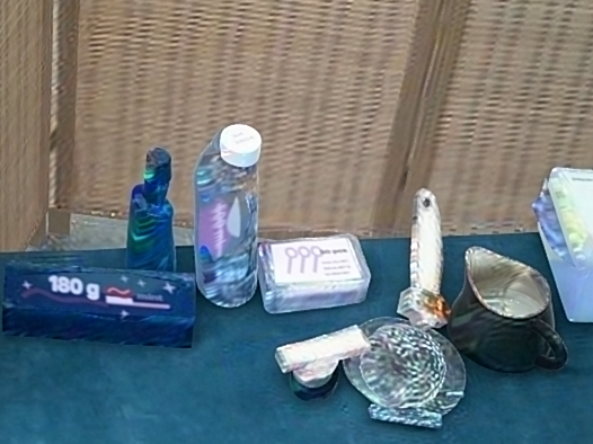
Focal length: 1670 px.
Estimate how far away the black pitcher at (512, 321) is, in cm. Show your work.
Actual size ≈ 9.3 cm
Edge pixels: (499, 371), (527, 266)
Size in pixels = √((527 - 499)² + (371 - 266)²) = 109 px
Distance = focal length × actual size / size in pixels = 1670 × 9.3 / 109 = 142.5 cm
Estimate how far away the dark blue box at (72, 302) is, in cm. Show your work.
Actual size ≈ 15.8 cm
Edge pixels: (3, 297), (194, 311)
Size in pixels = √((194 - 3)² + (311 - 297)²) = 192 px
Distance = focal length × actual size / size in pixels = 1670 × 15.8 / 192 = 137.4 cm
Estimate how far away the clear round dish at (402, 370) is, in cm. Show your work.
Actual size ≈ 10.3 cm
Edge pixels: (342, 361), (465, 380)
Size in pixels = √((465 - 342)² + (380 - 361)²) = 124 px
Distance = focal length × actual size / size in pixels = 1670 × 10.3 / 124 = 138.7 cm
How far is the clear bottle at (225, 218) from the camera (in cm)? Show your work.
Actual size ≈ 5.2 cm
Edge pixels: (193, 218), (256, 218)
Size in pixels = 256 - 193 = 63 px
Distance = focal length × actual size / size in pixels = 1670 × 5.2 / 63 = 137.8 cm
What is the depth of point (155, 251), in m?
1.41
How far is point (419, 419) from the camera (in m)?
1.35
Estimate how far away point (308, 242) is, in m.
1.46
